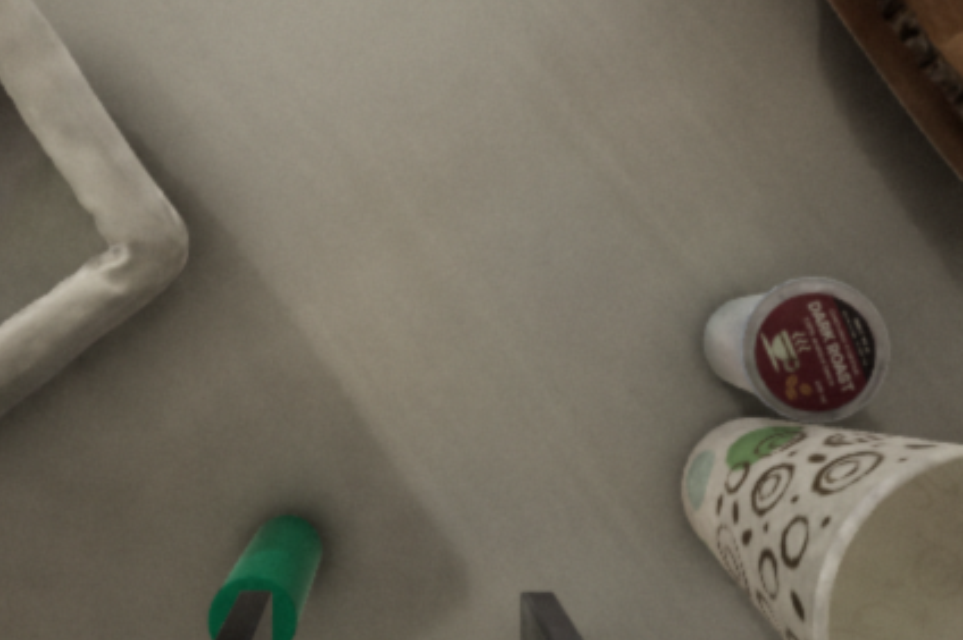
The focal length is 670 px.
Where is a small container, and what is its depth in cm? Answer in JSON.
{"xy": [786, 357], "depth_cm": 23.0}
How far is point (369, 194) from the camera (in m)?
0.283
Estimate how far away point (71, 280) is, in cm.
19.6
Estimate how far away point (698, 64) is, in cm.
28.1
